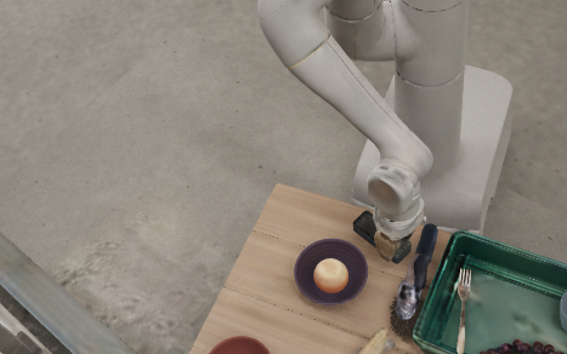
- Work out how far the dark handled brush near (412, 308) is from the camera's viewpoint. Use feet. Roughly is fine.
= 5
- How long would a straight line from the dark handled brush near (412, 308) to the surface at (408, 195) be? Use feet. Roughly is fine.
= 1
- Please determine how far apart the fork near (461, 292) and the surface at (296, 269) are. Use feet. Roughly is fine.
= 1
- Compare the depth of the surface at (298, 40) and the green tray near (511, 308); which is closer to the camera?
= surface at (298, 40)
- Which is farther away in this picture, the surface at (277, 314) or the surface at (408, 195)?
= surface at (277, 314)
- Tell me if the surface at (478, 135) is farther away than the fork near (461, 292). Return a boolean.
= True
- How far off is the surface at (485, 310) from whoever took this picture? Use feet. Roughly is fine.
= 5
